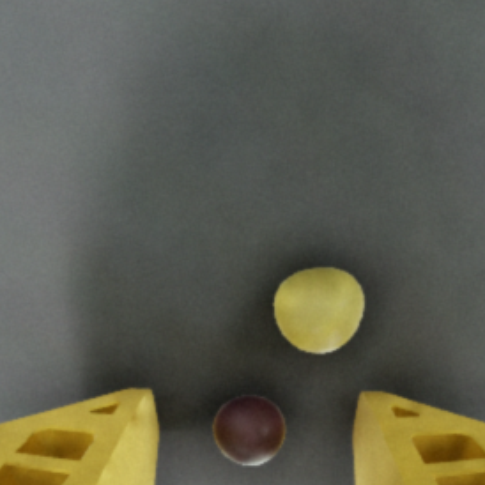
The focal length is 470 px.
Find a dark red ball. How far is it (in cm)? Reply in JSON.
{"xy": [259, 438], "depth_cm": 8.2}
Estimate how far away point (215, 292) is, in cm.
8.5
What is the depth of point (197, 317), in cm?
8.7
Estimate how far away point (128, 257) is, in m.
0.082
